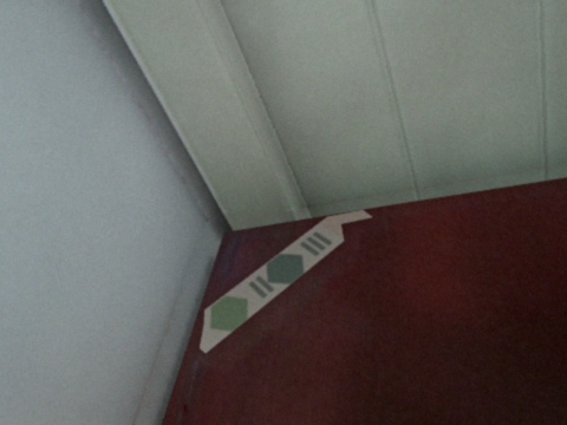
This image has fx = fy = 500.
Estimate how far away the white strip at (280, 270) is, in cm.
38.7
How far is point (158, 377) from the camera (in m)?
0.370
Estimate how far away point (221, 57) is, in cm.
36.6
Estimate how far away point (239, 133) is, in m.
0.410
